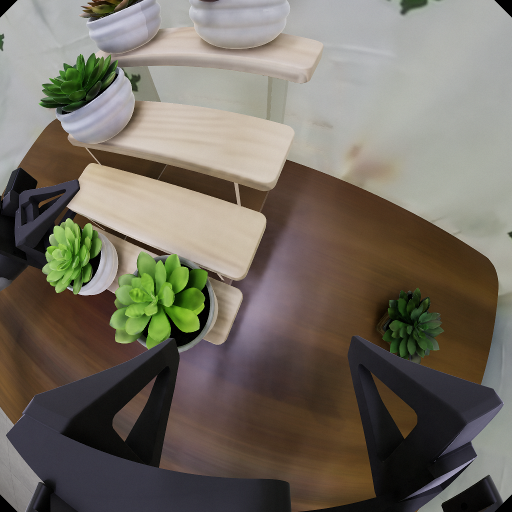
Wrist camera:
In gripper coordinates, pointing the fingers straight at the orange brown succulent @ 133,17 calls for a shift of 9.0 cm to the left and 20.6 cm up.
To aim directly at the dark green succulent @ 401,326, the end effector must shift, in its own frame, down.
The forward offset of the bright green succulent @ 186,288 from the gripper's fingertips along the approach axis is 4.7 cm.
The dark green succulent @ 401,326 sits 17.0 cm from the gripper's fingertips.
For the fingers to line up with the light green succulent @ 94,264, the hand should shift 14.8 cm to the left.
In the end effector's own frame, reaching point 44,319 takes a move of 31.8 cm to the left, 9.2 cm down and 10.9 cm forward.
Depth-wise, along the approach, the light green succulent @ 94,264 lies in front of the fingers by 7.6 cm.
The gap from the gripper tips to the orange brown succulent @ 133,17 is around 23.2 cm.
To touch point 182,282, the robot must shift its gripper 4.9 cm to the left, 1.8 cm up and 3.7 cm forward.
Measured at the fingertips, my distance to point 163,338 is 5.9 cm.
